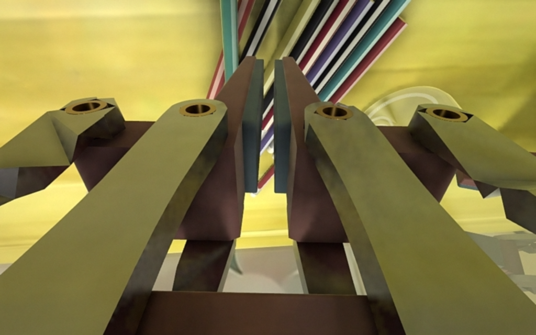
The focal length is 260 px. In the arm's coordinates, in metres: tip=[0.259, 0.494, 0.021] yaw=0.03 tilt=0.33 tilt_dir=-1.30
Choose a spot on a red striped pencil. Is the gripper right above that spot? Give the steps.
Red striped pencil: at (333, 19)
Where the gripper would land: (263, 36)
Offset right in the picture ~ 0.034 m
Offset up in the picture ~ 0.007 m
Picture right, in the arm's axes = (cos(yaw), sin(yaw)) = (cos(0.03), sin(0.03)) = (1.000, 0.030)
Picture up, in the arm's axes = (-sin(yaw), cos(yaw)) = (-0.030, 1.000)
Move = offset right * picture right + offset up * picture up = 0.034 * (1.000, 0.030) + 0.007 * (-0.030, 1.000) = (0.034, 0.008) m
Goal = tip + move = (0.259, 0.494) + (0.034, 0.008) = (0.293, 0.502) m
Length of the move = sqrt(0.034**2 + 0.008**2) = 0.035 m
Lined up (within 0.02 m)? 0.035 >= 0.02, so no
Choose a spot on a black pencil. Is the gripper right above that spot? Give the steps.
Black pencil: at (324, 10)
Where the gripper would land: (263, 36)
Offset right in the picture ~ 0.028 m
Offset up in the picture ~ 0.012 m
Picture right, in the arm's axes = (cos(yaw), sin(yaw)) = (cos(0.03), sin(0.03)) = (1.000, 0.030)
Picture up, in the arm's axes = (-sin(yaw), cos(yaw)) = (-0.030, 1.000)
Move = offset right * picture right + offset up * picture up = 0.028 * (1.000, 0.030) + 0.012 * (-0.030, 1.000) = (0.028, 0.013) m
Goal = tip + move = (0.259, 0.494) + (0.028, 0.013) = (0.287, 0.507) m
Length of the move = sqrt(0.028**2 + 0.013**2) = 0.031 m
Lined up (within 0.02 m)? 0.031 >= 0.02, so no
